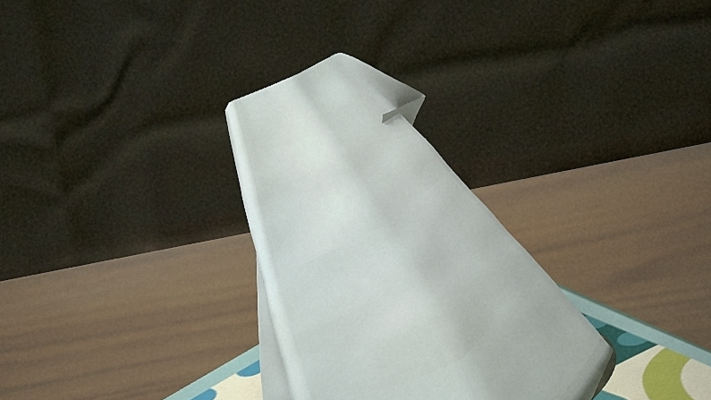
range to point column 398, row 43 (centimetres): 104.5
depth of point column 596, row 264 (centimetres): 100.9
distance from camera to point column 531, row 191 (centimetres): 106.2
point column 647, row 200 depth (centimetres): 104.4
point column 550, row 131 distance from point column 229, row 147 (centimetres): 12.7
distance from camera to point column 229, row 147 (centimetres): 105.6
